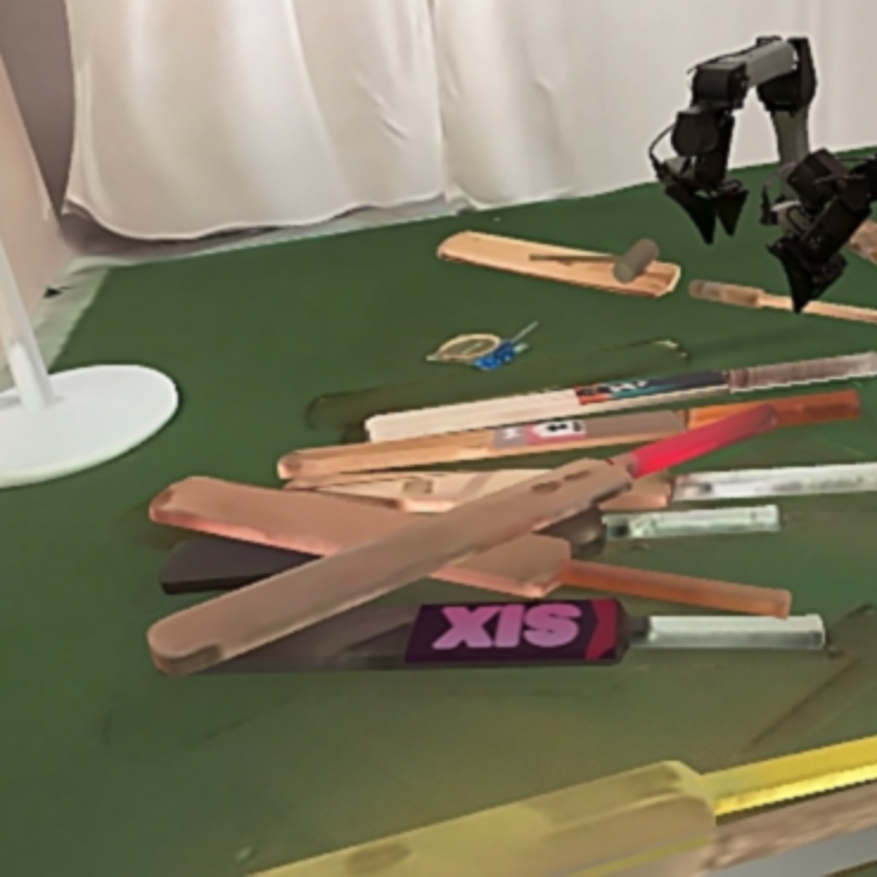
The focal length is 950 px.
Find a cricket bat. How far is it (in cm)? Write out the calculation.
Pixel: (363, 458)
Edge pixels: (277, 465), (860, 403)
Apparent size = sqrt((860 - 277)^2 + (465 - 403)^2) = 586 px
True size ≈ 84.5 cm
Distance = focal length * true size / apparent size = 950 * 84.5 / 586 = 137.0 cm
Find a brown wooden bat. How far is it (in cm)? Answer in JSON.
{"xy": [309, 534], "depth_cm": 116.3}
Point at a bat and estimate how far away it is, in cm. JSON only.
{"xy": [330, 579], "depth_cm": 101.3}
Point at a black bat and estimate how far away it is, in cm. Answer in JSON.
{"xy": [491, 634], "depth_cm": 101.2}
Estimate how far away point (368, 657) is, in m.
1.003
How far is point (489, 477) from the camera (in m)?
1.299
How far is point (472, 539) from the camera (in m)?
1.064
